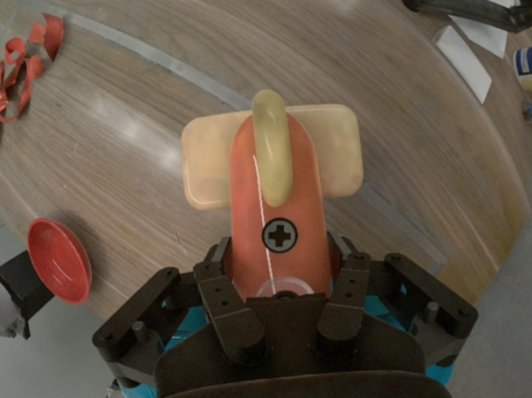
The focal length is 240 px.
Robot, is the red bowl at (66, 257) under 20 centimetres from your finger tips?
No

